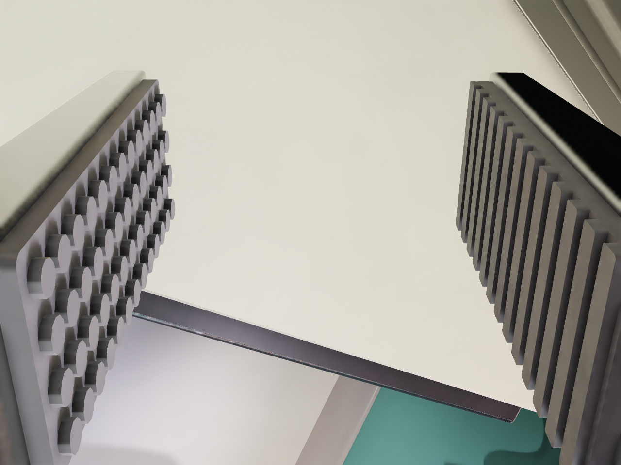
Please determine whether the surface at x=232, y=348 is closer to the camera than the surface at x=72, y=124. True or false?
Answer: False.
Distance of the surface at x=150, y=103 from camera < 13 cm? True or false?
Answer: True.
What's the range from the camera to the surface at x=340, y=238, in centimetres?
Answer: 24.3
How far off is the surface at x=596, y=107 from whoever took this picture, in centimetres?
Answer: 26.1
What depth does the camera see the surface at x=313, y=292 at, in centimetres?
Answer: 24.5
Tell me if the surface at x=274, y=282 is nearer to the camera than 40 cm. True or false?
Answer: True.
The surface at x=596, y=107 from the surface at x=313, y=292, distance, in centimetres?
Answer: 12.3
